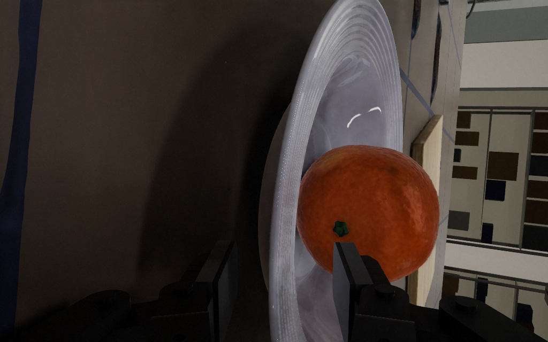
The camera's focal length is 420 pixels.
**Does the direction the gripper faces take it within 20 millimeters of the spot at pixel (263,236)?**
yes

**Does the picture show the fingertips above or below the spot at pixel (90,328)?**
above

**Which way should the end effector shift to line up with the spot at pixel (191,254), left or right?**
left

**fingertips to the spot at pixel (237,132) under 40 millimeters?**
no

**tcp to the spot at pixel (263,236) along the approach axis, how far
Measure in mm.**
32 millimeters

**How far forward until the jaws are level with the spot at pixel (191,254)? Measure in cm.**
0.8 centimeters

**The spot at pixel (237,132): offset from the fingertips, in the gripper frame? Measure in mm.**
left: 21 millimeters, up: 46 millimeters, forward: 39 millimeters

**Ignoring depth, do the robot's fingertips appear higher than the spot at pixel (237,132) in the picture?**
no

